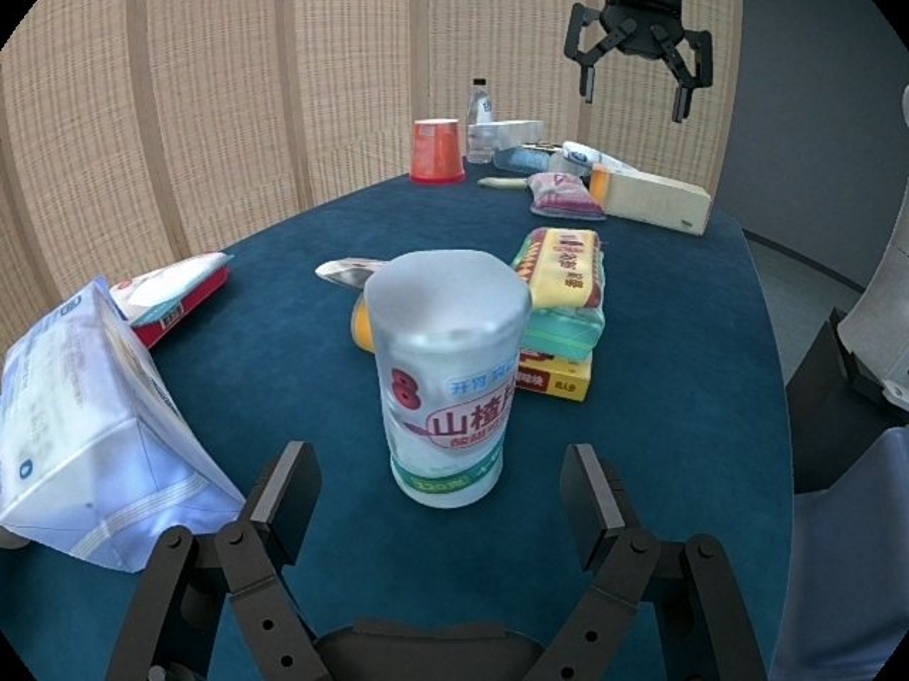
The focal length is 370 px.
To grasp the yellow curry box located at (540, 363), the jaws have to slide right.
In the photo, the spot at pixel (222, 290) is found to the left of the gripper.
In the wrist camera view, aligning the jaws with the spot at pixel (722, 500) takes a move of 0.17m right and 0.08m down.
The arm's lateral step to align the jaws with the spot at pixel (372, 424) is 0.05m left.
Along the tool axis, the yellow curry box located at (540, 363) sits beyond the tool tip by 0.12m.
The forward distance from the fingertips along the approach axis to the spot at pixel (372, 424) is 0.09m.
Along where the gripper points, the separation between its tips and the spot at pixel (722, 500) is 0.02m.
The distance between the lens and the spot at pixel (222, 290) is 0.37m.
